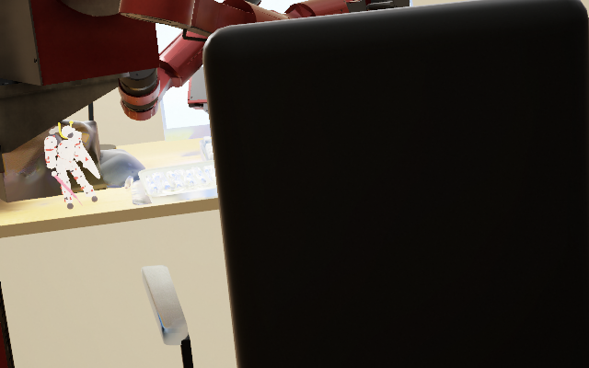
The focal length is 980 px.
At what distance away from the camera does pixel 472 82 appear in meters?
0.981

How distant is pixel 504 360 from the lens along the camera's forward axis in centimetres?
105.6

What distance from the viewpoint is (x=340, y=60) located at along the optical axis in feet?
3.117

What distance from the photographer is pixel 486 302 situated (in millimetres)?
1037

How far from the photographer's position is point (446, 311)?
3.381 ft

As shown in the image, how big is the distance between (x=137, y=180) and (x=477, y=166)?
3.412ft

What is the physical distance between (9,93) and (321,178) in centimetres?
60.1

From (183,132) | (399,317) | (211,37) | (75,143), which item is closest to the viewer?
(211,37)

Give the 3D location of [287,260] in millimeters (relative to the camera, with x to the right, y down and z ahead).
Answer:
(-7, 77, 984)

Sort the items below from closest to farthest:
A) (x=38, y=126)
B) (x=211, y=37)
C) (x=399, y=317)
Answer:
1. (x=211, y=37)
2. (x=399, y=317)
3. (x=38, y=126)

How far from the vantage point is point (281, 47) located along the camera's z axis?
938 millimetres

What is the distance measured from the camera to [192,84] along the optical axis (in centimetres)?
188.6

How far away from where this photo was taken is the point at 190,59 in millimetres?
1787

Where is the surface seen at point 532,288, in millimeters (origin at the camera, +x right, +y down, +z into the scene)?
(253, 111, 1044)

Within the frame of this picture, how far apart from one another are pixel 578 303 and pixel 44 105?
0.799 metres

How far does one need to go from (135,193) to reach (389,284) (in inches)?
35.31

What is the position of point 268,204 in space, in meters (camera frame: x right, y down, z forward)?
(-0.026, 0.020, 0.967)

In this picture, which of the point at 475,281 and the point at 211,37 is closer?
the point at 211,37

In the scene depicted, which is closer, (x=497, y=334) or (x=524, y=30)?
(x=524, y=30)

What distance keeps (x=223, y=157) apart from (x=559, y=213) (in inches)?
14.15

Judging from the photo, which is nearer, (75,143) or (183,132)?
(75,143)

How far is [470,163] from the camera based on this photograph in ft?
3.279

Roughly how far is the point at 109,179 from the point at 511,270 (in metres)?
1.043
